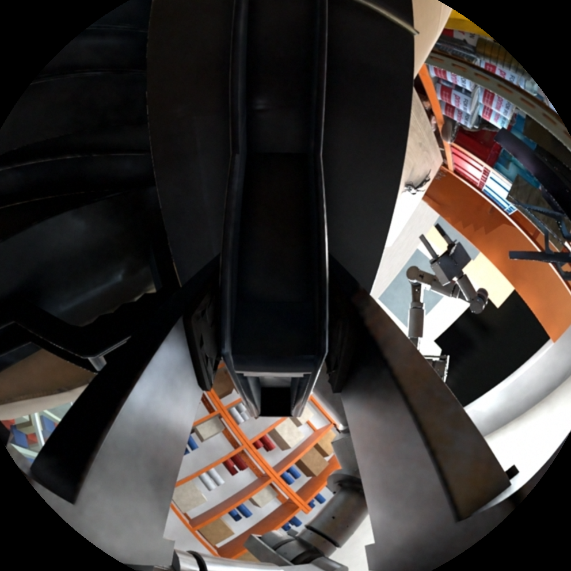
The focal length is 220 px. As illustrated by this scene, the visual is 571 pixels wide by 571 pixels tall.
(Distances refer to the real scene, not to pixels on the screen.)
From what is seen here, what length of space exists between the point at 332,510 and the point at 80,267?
0.526 meters

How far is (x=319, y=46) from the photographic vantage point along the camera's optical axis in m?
0.037

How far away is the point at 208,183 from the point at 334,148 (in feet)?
0.171

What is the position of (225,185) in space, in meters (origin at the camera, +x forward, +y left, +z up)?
(0.082, 0.024, 0.040)

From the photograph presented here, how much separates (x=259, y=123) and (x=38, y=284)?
15.3 centimetres

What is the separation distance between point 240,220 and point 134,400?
0.060m

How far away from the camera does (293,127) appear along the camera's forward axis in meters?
0.066

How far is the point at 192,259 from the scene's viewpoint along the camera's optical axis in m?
0.108

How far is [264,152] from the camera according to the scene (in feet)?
0.239

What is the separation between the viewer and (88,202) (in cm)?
8.2

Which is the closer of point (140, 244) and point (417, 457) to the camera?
point (417, 457)

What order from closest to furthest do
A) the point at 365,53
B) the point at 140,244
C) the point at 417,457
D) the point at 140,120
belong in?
the point at 417,457 < the point at 365,53 < the point at 140,120 < the point at 140,244

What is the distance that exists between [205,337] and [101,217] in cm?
11.4

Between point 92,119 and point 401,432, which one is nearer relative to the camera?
point 401,432

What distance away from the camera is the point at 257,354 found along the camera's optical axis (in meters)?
0.055

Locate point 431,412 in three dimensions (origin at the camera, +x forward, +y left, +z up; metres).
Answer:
(0.019, -0.017, -0.015)

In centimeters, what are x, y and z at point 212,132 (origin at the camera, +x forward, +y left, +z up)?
(6.6, 2.7, 5.7)

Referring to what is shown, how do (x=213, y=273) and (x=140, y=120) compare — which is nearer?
(x=213, y=273)

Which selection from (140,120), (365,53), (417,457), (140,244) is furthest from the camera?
(140,244)

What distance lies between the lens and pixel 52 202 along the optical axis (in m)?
0.083

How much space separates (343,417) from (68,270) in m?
0.572

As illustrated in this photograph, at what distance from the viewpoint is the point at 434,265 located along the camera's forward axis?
2.047 ft

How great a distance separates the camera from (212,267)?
6.5 centimetres
